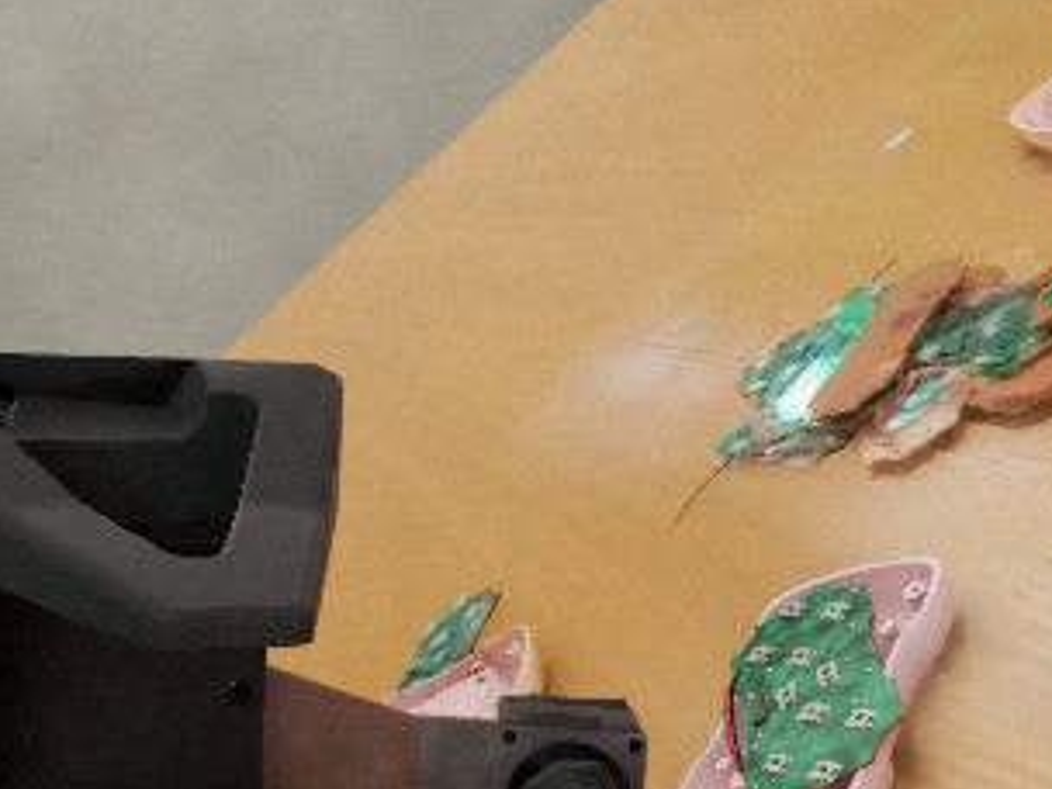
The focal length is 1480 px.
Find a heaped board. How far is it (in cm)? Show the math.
Location: (887, 423)
Endpoints: (858, 443), (968, 370)
Apparent size = √((968 - 858)² + (443 - 370)²) = 132 px
Physical size ≈ 3.7 cm
Depth = focal length × physical size / apparent size = 1480 × 3.7 / 132 = 41.5 cm
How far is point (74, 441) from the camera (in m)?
0.185
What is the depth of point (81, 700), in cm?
22.7
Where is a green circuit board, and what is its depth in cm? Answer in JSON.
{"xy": [787, 666], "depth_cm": 36.4}
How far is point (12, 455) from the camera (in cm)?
16.5
